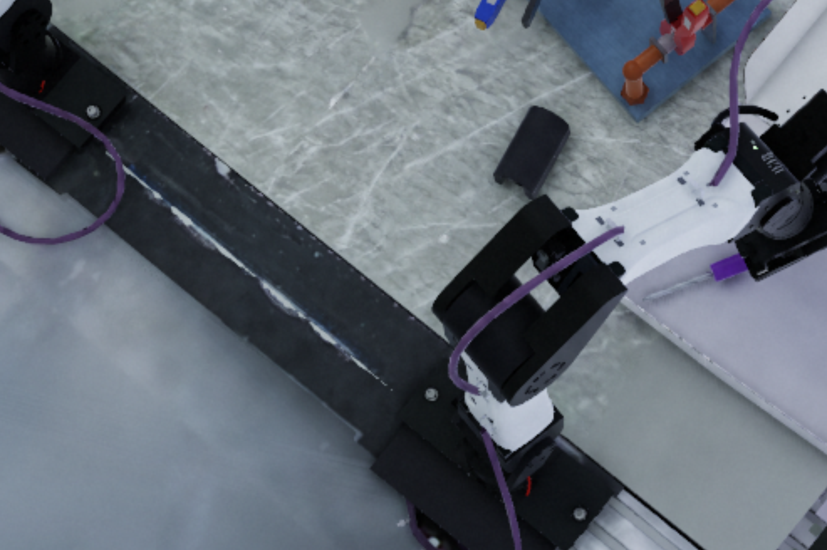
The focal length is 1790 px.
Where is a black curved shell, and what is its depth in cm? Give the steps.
Position in the image: (525, 146)
Opposite edges: (515, 184), (554, 112)
Size in the image = sqrt((554 - 515)^2 + (184 - 112)^2) = 82 px
True size: about 7.8 cm
Depth = focal length * true size / size in the image = 1790 * 7.8 / 82 = 170.3 cm
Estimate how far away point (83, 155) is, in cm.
173.0
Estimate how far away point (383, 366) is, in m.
1.674
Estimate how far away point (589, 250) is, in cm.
121.7
